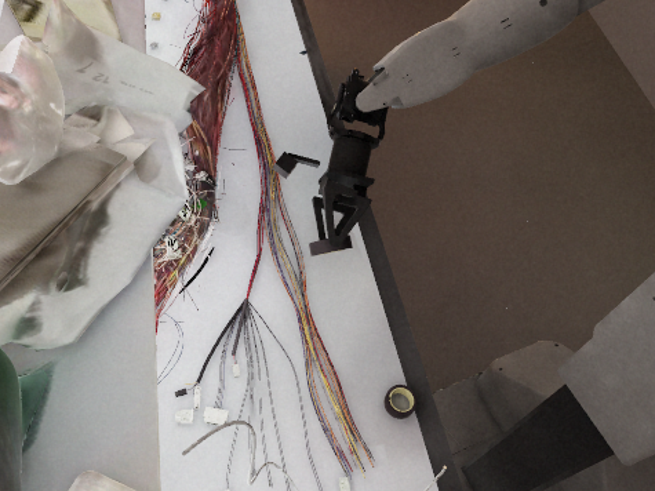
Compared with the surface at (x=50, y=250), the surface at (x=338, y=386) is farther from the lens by 346 millimeters.
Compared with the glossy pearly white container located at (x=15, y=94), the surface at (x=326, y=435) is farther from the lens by 266 millimeters.
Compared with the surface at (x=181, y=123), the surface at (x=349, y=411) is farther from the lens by 170 millimeters.
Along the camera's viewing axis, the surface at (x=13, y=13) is 722 millimeters out.
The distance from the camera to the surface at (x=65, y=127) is 583 millimeters.
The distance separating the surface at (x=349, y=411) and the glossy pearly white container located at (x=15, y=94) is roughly 598 millimeters.
